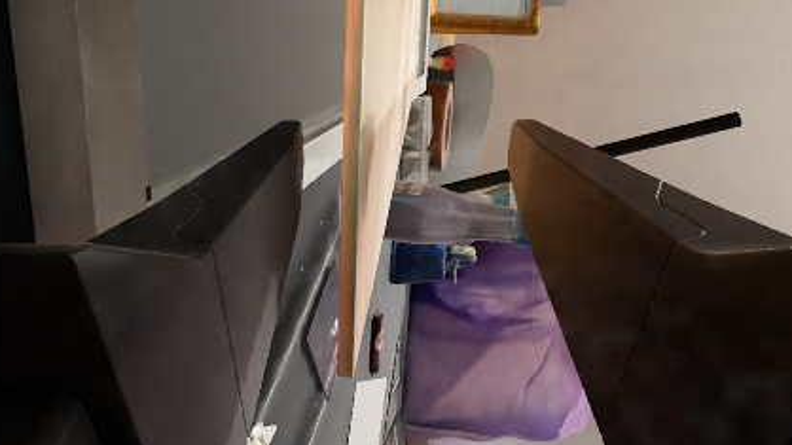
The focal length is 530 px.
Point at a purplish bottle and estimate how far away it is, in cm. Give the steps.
Location: (406, 222)
Edge pixels: (447, 242), (454, 193)
Apparent size = √((454 - 447)² + (242 - 193)²) = 49 px
True size ≈ 4.2 cm
Depth = focal length · true size / apparent size = 530 · 4.2 / 49 = 45.4 cm
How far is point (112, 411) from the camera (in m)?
0.045
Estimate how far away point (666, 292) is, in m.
0.063
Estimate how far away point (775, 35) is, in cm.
121.1
